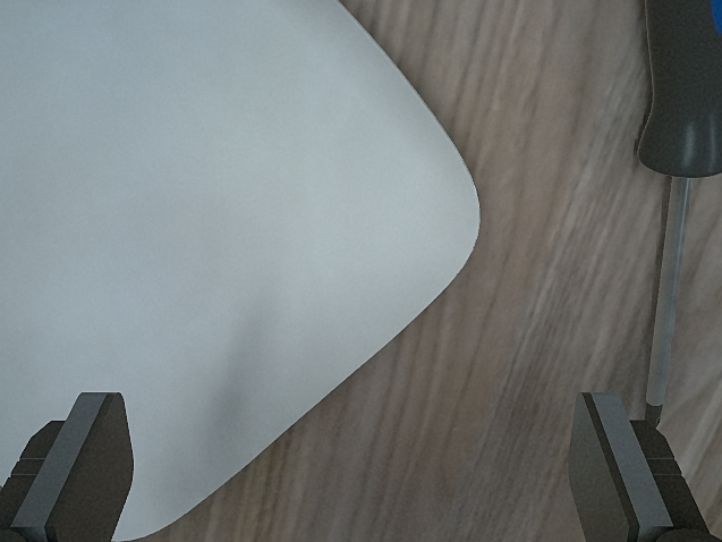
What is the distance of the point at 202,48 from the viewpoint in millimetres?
260

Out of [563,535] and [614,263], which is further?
[563,535]

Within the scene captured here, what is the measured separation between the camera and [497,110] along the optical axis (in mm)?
274

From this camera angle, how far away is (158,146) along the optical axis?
276 millimetres

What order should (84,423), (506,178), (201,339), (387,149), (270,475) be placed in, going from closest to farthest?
1. (84,423)
2. (387,149)
3. (506,178)
4. (201,339)
5. (270,475)

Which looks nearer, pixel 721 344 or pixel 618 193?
pixel 618 193

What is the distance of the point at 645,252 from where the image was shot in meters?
0.30

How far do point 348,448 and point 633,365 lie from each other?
0.11m

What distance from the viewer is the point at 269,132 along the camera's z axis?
0.888ft

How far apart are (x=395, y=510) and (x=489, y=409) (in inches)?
2.40

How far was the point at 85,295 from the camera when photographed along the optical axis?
0.988ft

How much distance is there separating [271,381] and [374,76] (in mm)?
116

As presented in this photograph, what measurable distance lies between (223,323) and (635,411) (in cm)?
15.7

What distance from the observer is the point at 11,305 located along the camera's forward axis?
0.30 meters

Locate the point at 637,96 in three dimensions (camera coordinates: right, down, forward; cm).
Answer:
(8.7, -5.5, 27.2)

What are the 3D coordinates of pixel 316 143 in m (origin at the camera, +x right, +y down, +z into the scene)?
(-0.014, -0.039, 0.269)

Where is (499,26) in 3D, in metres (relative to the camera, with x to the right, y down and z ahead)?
(0.042, -0.074, 0.263)

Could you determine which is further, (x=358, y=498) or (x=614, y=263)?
(x=358, y=498)

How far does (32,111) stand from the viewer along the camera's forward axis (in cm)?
27.2

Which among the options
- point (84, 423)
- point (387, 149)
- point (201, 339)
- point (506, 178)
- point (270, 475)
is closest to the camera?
point (84, 423)

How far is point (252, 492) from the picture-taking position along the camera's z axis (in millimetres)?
347

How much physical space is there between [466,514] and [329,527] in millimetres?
56

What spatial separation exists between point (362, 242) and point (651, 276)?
0.10 metres
